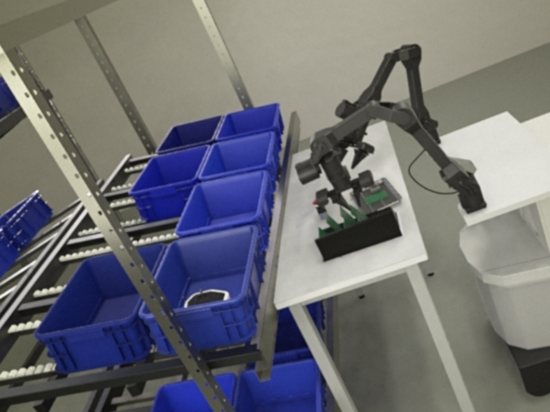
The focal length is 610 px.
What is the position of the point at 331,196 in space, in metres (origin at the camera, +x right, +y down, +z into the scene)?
(0.172, -0.029, 1.834)

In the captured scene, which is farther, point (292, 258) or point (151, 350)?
point (292, 258)

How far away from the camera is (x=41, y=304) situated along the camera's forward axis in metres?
2.16

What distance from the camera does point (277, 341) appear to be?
2.56m

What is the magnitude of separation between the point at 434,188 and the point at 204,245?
2.29 meters

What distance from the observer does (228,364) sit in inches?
64.12

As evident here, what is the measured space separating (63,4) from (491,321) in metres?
1.81

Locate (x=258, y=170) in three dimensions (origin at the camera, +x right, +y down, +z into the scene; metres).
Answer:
(-0.064, -0.142, 2.448)

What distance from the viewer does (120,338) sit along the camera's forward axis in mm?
1683

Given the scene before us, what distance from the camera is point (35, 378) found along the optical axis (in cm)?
183.0

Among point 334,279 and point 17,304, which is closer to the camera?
point 334,279

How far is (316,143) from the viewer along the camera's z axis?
1.73 m

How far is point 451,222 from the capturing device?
11.344 feet

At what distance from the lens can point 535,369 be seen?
209.7cm

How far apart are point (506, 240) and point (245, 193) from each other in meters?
1.00

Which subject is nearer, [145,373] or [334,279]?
[145,373]

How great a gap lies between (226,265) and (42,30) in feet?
3.04
